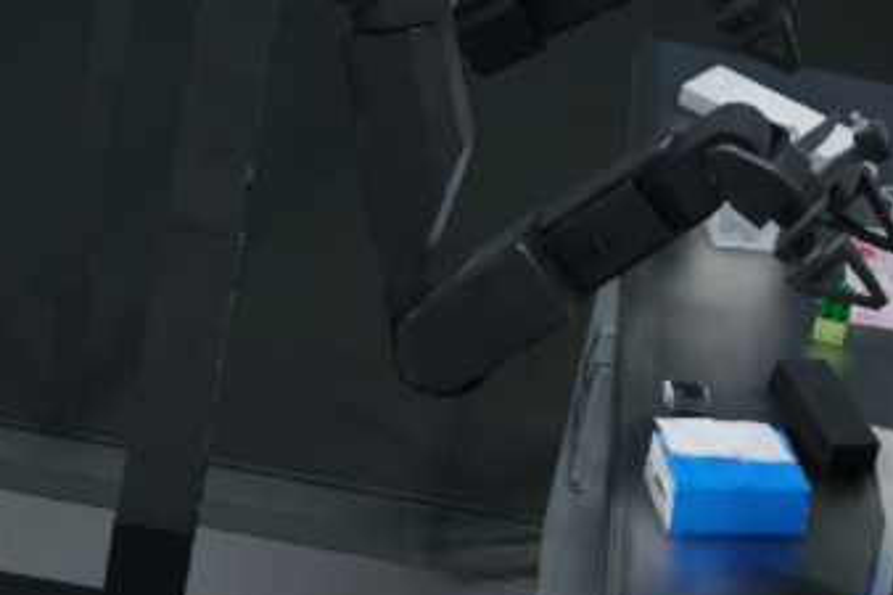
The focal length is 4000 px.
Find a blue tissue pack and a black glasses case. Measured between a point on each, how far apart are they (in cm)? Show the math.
Blue tissue pack: at (690, 466), depth ≈ 378.3 cm
Black glasses case: at (844, 440), depth ≈ 390.9 cm
Offset in the image plane ≈ 15.9 cm
Depth offset = 390.9 - 378.3 = 12.6 cm
Distance = sqrt(offset in the image plane^2 + depth offset^2) = sqrt(15.9^2 + 12.6^2) = 20.3 cm
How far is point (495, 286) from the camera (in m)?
3.500
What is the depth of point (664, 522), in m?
3.788
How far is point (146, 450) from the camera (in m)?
3.929
